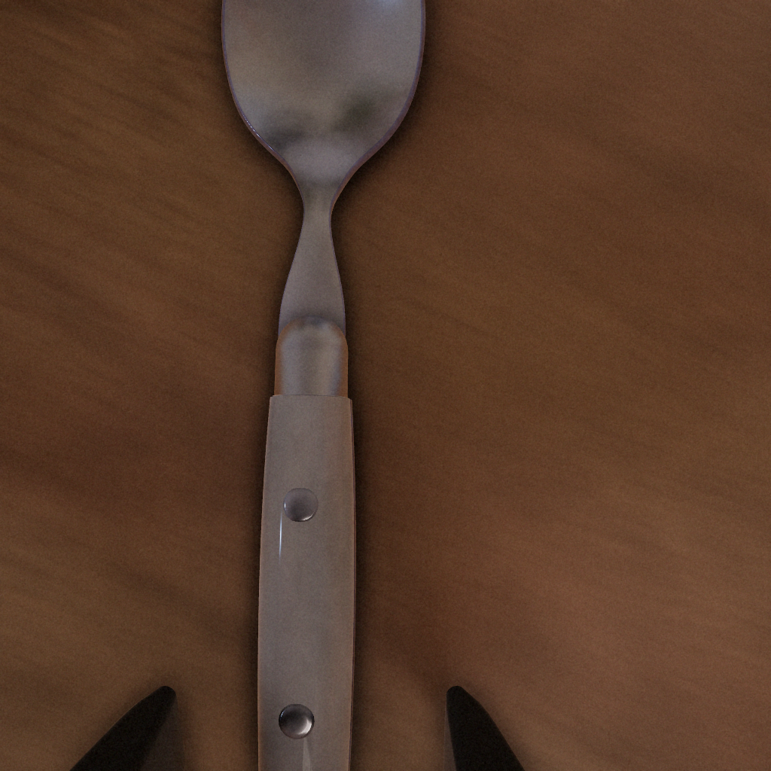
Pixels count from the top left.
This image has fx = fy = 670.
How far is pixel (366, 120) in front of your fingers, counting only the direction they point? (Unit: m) 0.046 m
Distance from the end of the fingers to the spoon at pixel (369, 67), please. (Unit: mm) 109 mm
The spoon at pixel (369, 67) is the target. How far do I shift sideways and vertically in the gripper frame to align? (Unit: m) Right 0.009 m, then up 0.096 m
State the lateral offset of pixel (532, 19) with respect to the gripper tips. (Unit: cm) Right 3.8 cm
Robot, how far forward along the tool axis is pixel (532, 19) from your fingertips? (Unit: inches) 2.3 in
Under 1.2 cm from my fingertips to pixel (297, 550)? No
